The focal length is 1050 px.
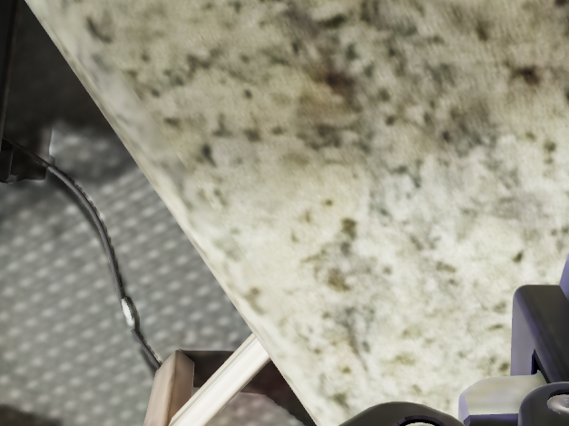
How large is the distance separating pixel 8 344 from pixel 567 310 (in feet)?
4.399

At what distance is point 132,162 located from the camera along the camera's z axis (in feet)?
4.338

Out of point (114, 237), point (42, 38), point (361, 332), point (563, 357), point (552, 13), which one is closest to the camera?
point (563, 357)

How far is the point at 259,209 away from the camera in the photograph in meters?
0.308

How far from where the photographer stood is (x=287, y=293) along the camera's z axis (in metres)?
0.316

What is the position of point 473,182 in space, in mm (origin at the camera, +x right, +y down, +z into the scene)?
(55, -9, 302)

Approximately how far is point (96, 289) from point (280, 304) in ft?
3.593

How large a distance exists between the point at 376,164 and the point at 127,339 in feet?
3.752

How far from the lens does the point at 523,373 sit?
0.501 feet

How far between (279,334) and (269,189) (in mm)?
47

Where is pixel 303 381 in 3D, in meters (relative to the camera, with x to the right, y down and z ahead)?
(0.006, 0.053, 0.328)

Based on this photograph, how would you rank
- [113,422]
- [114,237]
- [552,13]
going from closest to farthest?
[552,13] < [114,237] < [113,422]

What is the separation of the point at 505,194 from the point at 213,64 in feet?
0.301

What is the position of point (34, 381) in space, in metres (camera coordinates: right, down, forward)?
(-0.337, 0.227, 1.433)

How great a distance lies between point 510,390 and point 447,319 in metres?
0.186

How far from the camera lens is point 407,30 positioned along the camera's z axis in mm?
288

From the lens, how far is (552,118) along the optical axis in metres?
0.295

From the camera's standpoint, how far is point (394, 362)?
32.3 cm

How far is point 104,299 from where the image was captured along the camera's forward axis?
138.7 cm

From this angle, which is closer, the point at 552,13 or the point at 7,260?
the point at 552,13

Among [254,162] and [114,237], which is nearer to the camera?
[254,162]

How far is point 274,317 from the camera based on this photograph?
320mm

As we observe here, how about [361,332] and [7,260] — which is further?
[7,260]
